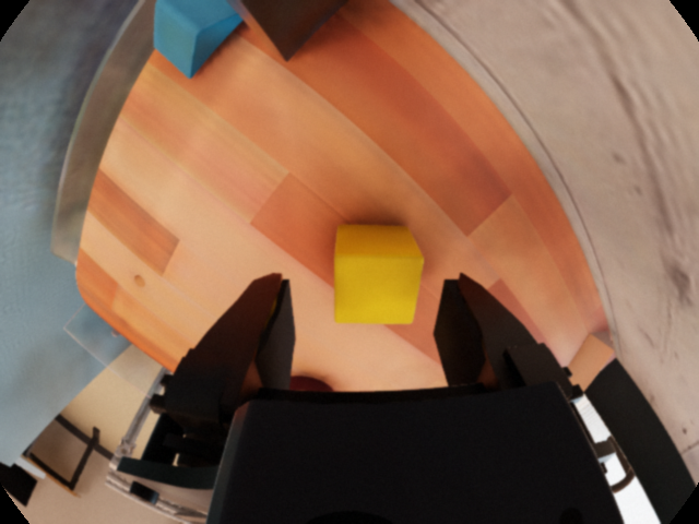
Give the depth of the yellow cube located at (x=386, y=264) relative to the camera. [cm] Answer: 9 cm.
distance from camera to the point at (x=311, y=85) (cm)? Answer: 9 cm.
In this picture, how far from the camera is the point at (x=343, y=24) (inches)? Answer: 3 in.
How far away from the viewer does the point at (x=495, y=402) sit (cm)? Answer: 2 cm.
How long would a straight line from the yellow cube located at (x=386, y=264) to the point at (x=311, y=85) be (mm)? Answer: 71 mm.
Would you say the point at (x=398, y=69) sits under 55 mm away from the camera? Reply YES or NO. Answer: NO.
